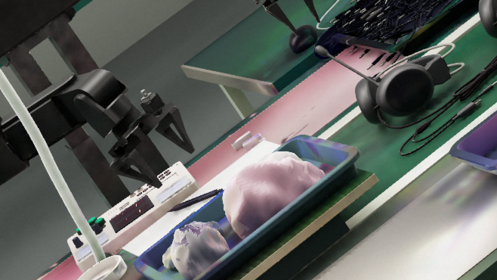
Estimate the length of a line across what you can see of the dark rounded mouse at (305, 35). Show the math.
Actual size ≈ 6.4 cm
Endpoints: (289, 46), (315, 29)
Size in pixels = sqrt((315 - 289)^2 + (46 - 29)^2) = 31 px
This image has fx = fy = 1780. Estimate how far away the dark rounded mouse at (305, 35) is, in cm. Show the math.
Depth = focal length * actual size / size in pixels = 1780 * 6.4 / 31 = 367.5 cm
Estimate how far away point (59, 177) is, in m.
2.866
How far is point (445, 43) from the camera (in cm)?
295.7
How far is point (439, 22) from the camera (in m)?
3.172
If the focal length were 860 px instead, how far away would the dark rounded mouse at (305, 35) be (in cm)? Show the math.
Depth = focal length * actual size / size in pixels = 860 * 6.4 / 31 = 177.5 cm
